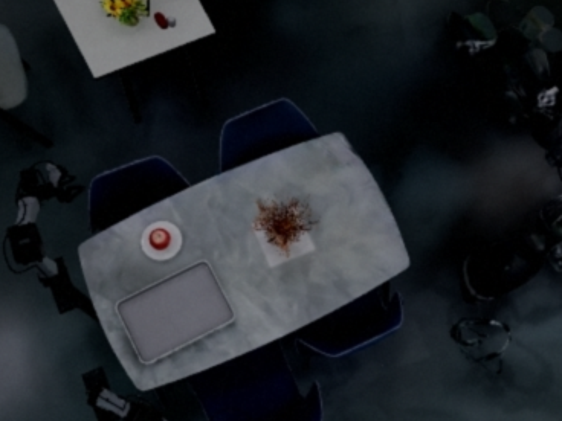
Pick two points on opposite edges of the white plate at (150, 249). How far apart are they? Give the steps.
Physical span ~ 15.4 cm
Opposite edges: (147, 254), (175, 226)
Span in pixels = sqrt((175 - 147)**2 + (254 - 226)**2) = 40 px
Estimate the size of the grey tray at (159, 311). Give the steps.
Physical span ~ 39.4 cm
Opposite edges: (128, 335), (222, 288)
Span in pixels = sqrt((222 - 128)**2 + (335 - 288)**2) = 105 px
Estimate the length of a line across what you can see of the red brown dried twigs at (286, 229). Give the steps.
Physical span ~ 15.1 cm
Opposite edges: (285, 207), (287, 247)
Span in pixels = sqrt((287 - 285)**2 + (247 - 207)**2) = 40 px
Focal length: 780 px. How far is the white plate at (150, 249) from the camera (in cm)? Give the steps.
Distance from the camera = focal length * physical span / span in pixels = 780 * 15.4 / 40 = 300.3 cm
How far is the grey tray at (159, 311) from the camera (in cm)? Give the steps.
Distance from the camera = focal length * physical span / span in pixels = 780 * 39.4 / 105 = 292.7 cm
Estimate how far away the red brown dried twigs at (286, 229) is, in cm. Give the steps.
Distance from the camera = focal length * physical span / span in pixels = 780 * 15.1 / 40 = 294.4 cm
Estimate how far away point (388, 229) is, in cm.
308.1
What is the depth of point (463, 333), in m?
3.722
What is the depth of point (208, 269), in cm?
300.3
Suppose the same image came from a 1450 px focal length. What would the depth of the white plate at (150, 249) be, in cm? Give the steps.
Distance from the camera = focal length * physical span / span in pixels = 1450 * 15.4 / 40 = 558.2 cm
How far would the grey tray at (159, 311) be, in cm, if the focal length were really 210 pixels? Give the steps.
Distance from the camera = focal length * physical span / span in pixels = 210 * 39.4 / 105 = 78.8 cm
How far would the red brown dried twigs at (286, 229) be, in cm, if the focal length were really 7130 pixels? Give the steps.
Distance from the camera = focal length * physical span / span in pixels = 7130 * 15.1 / 40 = 2691.6 cm
